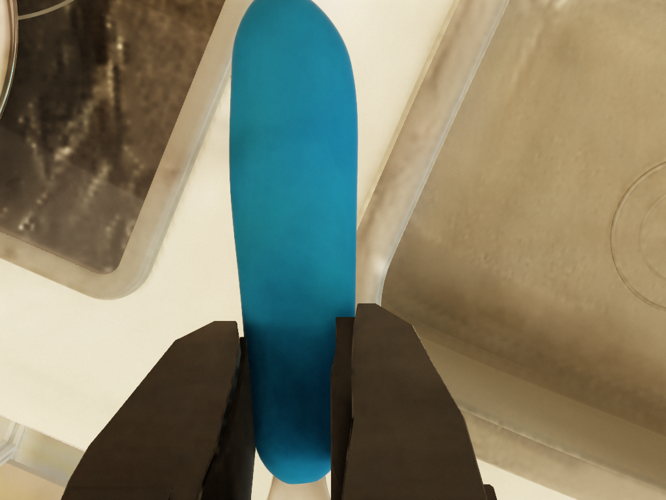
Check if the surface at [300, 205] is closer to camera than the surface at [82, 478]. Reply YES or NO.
NO
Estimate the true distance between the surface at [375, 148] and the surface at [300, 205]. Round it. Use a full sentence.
The distance from the surface at [375, 148] to the surface at [300, 205] is 0.08 m.
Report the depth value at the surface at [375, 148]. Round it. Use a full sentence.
The estimated depth of the surface at [375, 148] from the camera is 0.17 m.
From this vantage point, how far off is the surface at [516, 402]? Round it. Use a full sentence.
The distance between the lens and the surface at [516, 402] is 0.20 m.
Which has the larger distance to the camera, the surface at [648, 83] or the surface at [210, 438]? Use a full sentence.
Between the surface at [210, 438] and the surface at [648, 83], the one that lies farther from the camera is the surface at [648, 83].
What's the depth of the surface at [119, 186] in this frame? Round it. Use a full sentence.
From the lens, the surface at [119, 186] is about 0.17 m away.
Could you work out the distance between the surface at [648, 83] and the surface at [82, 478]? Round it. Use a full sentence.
Taking depth into account, the surface at [648, 83] and the surface at [82, 478] are 0.24 m apart.
